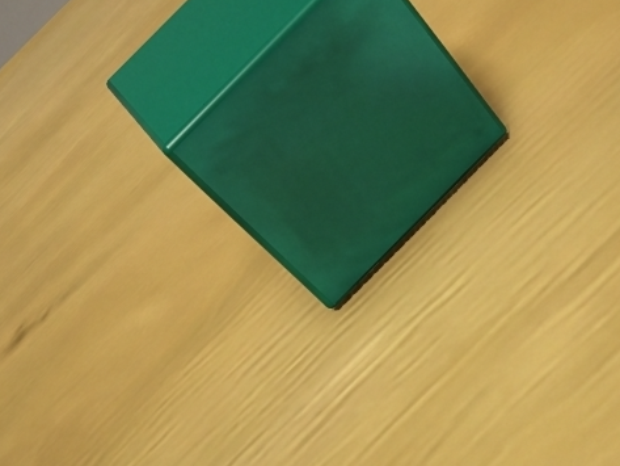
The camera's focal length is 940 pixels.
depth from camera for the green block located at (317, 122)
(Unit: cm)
16.9cm
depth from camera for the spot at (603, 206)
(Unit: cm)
16.0cm
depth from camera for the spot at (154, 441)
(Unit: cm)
19.7cm
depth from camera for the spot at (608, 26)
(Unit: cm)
19.0cm
